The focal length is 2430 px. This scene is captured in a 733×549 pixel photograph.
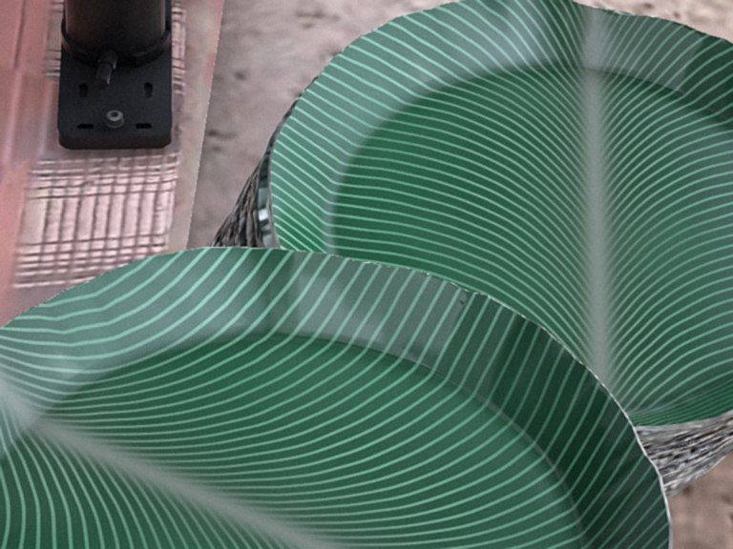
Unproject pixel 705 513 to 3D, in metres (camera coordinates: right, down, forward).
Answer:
(0.179, 0.126, 1.282)

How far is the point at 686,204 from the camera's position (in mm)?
1304

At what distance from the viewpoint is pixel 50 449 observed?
103.9 centimetres

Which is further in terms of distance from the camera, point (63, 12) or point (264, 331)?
point (63, 12)

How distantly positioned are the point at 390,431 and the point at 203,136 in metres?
0.48

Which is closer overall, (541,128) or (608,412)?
(608,412)

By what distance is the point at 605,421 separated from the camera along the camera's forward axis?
104.1 centimetres

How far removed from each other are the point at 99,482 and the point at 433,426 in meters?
0.15

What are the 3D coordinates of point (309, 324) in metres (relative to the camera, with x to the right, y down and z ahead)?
(-0.026, 0.023, 1.102)

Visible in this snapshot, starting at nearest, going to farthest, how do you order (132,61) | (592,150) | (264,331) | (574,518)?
(574,518)
(264,331)
(592,150)
(132,61)

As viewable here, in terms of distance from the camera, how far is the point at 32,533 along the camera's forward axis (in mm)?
1001

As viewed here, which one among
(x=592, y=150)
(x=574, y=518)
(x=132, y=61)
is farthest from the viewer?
(x=132, y=61)

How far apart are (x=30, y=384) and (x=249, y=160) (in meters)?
0.45

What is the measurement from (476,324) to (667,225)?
0.24 m

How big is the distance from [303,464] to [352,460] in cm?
2.1

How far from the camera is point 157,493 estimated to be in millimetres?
1022

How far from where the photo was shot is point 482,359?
1082 millimetres

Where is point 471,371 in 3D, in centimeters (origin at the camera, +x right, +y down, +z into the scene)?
(4.7, 4.3, 108.2)

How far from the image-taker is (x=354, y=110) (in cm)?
133.6

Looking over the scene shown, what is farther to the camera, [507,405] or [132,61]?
[132,61]

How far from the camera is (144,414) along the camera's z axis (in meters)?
1.06

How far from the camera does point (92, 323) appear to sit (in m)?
1.08

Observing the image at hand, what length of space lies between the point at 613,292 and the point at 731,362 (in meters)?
0.07
